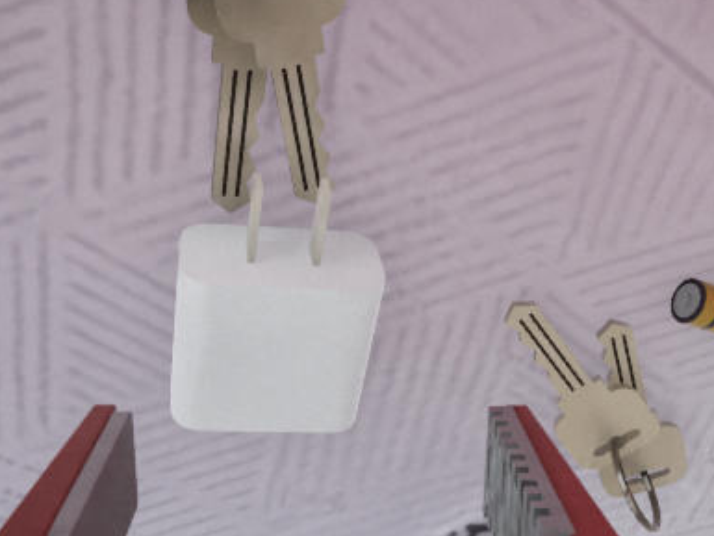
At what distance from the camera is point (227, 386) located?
7.06 inches

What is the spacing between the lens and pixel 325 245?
183 millimetres

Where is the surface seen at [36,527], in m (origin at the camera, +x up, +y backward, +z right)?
(-0.033, -0.114, -0.041)

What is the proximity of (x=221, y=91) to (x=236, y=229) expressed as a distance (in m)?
0.030

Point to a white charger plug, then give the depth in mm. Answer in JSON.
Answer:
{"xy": [288, 342], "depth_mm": 176}

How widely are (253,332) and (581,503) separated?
0.073 metres

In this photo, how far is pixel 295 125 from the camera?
0.170 meters

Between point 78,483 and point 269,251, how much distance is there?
0.213 ft

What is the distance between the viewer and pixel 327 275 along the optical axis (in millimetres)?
174

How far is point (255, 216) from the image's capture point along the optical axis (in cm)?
16.8

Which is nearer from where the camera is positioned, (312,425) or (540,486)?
(540,486)

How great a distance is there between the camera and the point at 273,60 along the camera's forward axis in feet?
0.530

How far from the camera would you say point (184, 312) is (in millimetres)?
171

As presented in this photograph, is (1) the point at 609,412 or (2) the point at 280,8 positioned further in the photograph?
(1) the point at 609,412

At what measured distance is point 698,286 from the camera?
20.6cm

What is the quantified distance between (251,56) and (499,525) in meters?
0.090

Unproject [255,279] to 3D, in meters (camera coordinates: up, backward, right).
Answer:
(-0.002, -0.169, -0.019)

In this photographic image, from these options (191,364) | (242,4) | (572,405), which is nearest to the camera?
(242,4)
